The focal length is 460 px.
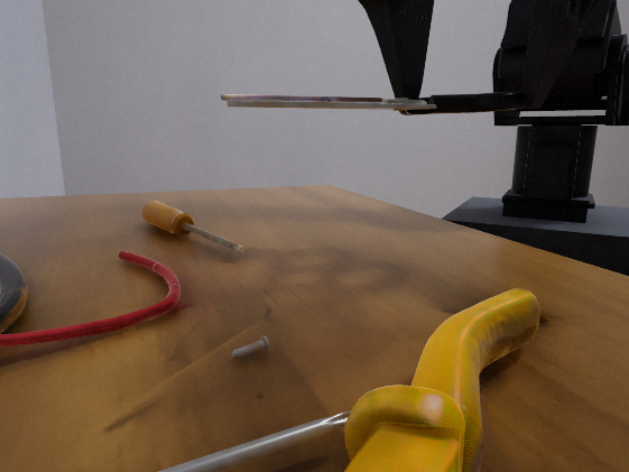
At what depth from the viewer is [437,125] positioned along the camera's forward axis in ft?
6.688

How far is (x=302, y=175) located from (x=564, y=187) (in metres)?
1.559

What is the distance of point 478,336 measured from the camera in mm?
112

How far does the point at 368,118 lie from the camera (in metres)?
1.917

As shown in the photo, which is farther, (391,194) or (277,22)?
(391,194)

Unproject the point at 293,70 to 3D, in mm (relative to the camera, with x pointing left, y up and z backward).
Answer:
(82, 636, -1767)

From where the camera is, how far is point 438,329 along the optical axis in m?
0.115

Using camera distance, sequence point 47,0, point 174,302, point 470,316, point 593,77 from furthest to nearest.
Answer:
point 47,0 > point 593,77 > point 174,302 > point 470,316

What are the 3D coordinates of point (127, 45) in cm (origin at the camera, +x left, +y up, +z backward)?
(63.4, 64.5, -155.6)

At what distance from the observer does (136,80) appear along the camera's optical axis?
158.8 centimetres

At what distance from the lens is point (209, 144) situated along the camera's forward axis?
171.8 cm

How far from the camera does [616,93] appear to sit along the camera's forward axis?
0.320 m

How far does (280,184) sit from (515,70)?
1.537m

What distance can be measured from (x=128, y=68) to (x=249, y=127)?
45.8 centimetres

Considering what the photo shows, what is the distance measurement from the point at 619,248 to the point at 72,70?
5.464ft

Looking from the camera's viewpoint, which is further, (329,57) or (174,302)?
(329,57)

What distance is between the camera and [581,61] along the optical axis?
0.313 metres

